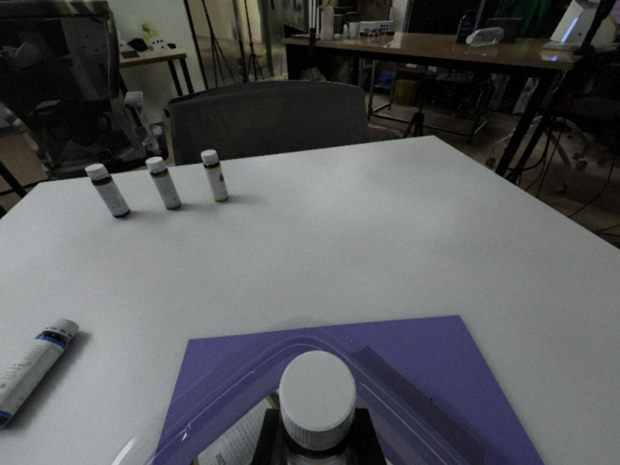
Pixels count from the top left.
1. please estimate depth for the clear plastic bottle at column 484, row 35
About 45.6 inches.
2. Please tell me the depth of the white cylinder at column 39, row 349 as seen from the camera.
Estimated at 8.6 inches.
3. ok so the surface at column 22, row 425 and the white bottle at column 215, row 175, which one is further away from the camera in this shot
That's the white bottle at column 215, row 175.
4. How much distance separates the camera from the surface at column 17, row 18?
I'd say 32.9 inches.
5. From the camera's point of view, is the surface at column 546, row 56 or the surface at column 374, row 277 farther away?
It would be the surface at column 546, row 56.
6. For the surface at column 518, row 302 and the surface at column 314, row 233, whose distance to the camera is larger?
It would be the surface at column 314, row 233.
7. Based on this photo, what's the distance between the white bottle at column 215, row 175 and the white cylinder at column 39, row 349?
Roughly 10.3 inches.
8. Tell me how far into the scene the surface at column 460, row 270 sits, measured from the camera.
I'd estimate 12.0 inches.
